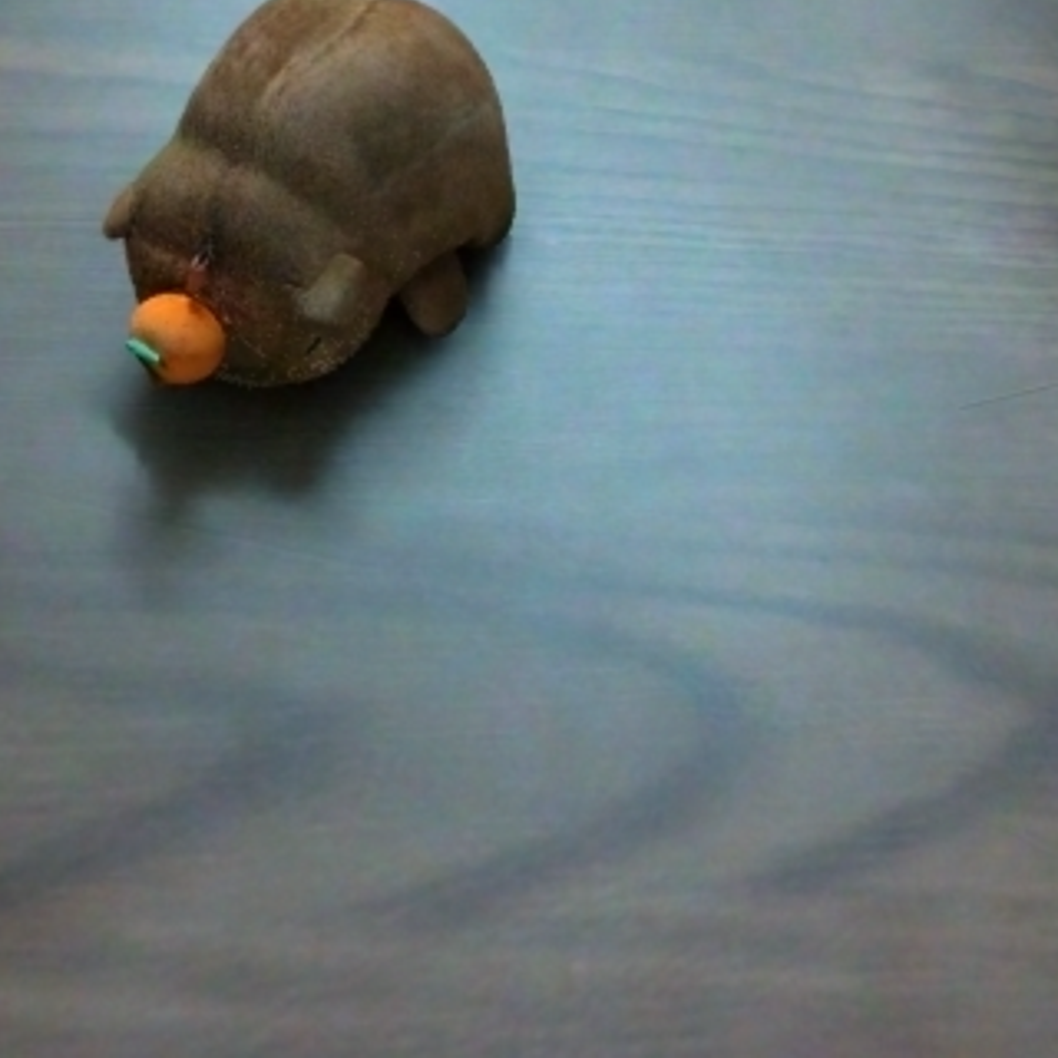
The brown plush toy @ (x=289, y=209) is approximately 4.3 in in width.
The distance from the camera to the brown plush toy @ (x=289, y=209) is 9.3 in.
